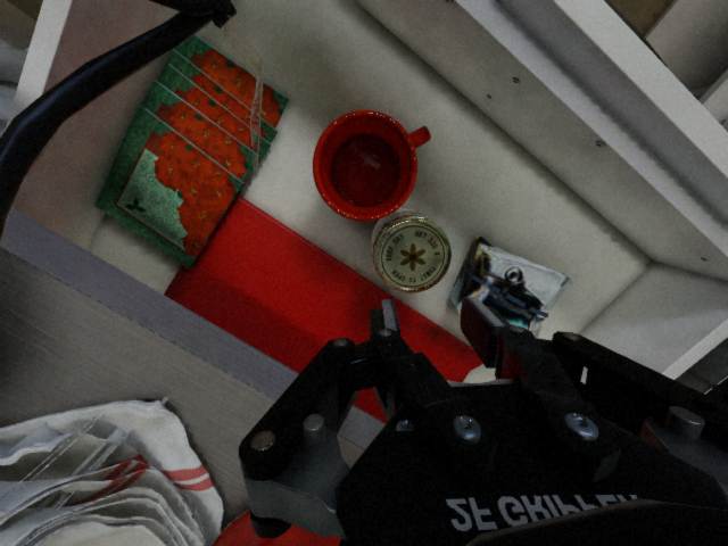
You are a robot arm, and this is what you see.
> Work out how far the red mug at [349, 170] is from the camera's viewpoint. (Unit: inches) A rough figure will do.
13 inches
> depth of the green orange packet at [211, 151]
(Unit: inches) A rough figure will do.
12 inches
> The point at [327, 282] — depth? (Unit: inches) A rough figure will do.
14 inches
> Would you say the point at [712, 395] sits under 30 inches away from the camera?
yes
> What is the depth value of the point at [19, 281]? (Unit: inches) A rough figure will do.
7 inches
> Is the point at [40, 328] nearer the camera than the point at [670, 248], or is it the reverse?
the point at [40, 328]
